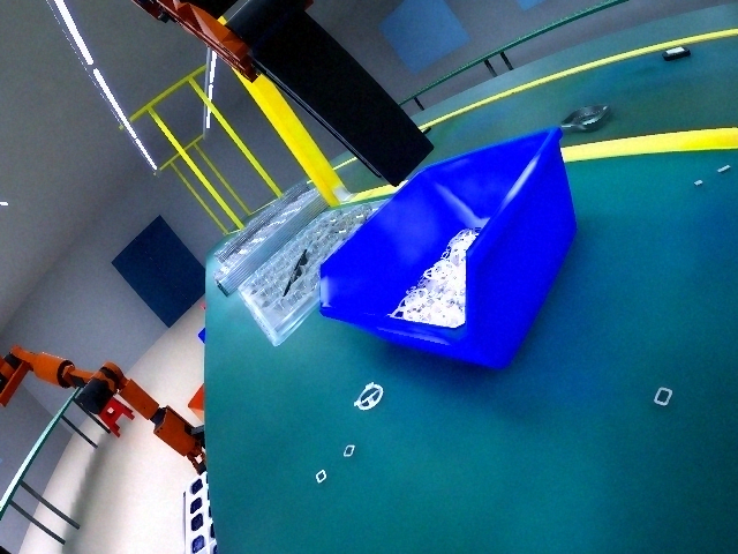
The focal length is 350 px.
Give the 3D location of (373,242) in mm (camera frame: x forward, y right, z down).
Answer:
(222, 3, -22)

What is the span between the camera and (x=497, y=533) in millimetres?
87

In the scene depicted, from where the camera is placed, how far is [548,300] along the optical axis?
15.7 centimetres

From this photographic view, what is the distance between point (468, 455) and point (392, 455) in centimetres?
3.7

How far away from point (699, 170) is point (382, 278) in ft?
0.716

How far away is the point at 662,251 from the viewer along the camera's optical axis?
0.411ft

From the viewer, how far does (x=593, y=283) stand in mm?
144

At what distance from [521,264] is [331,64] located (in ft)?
0.352

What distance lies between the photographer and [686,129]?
172 millimetres

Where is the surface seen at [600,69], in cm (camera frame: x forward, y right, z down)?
(41.2, 37.4, -33.5)

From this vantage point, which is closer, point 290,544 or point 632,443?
point 632,443

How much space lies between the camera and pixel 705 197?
0.402 ft

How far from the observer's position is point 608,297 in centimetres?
13.2

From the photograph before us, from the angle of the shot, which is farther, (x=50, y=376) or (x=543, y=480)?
(x=50, y=376)

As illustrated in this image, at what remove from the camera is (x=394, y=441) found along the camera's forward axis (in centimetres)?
14.8

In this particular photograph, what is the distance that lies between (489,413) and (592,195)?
0.161 metres
